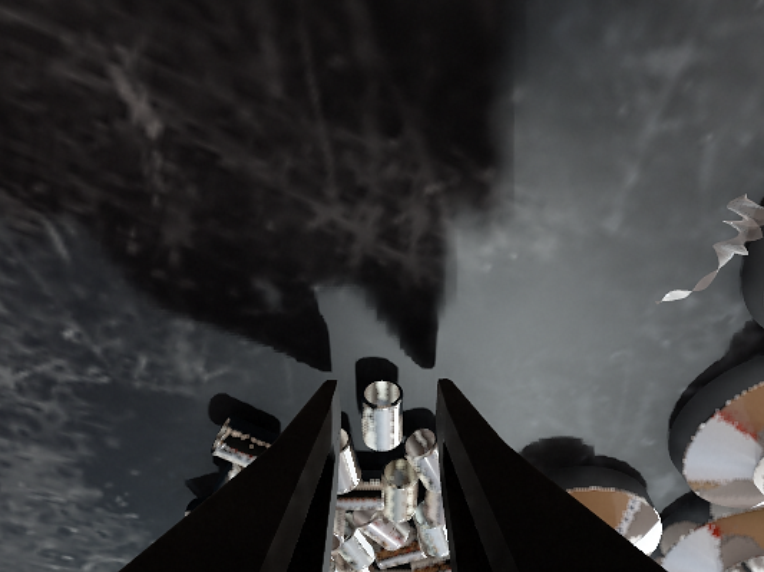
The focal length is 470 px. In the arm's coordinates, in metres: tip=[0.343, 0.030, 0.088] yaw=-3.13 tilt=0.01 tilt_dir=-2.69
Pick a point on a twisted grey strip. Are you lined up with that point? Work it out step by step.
Twisted grey strip: at (751, 208)
Where the gripper would land: (387, 371)
Gap right in the image ≈ 0.078 m
Gap up in the image ≈ 0.047 m
Image right, in the arm's axes = (cos(yaw), sin(yaw)) = (cos(-3.13), sin(-3.13)) = (-1.000, -0.012)
Image up, in the arm's axes = (-sin(yaw), cos(yaw)) = (0.012, -1.000)
Move = gap right × image right + gap up × image up = 0.078 × (-1.000, -0.012) + 0.047 × (0.012, -1.000) = (-0.077, -0.048) m
New position = tip + move = (0.343, 0.030) + (-0.077, -0.048) = (0.266, -0.018) m
Distance to move = √((-0.077)² + (-0.048)²) = 0.091 m
Lined up (within 0.02 m)? 0.091 ≥ 0.02, so no
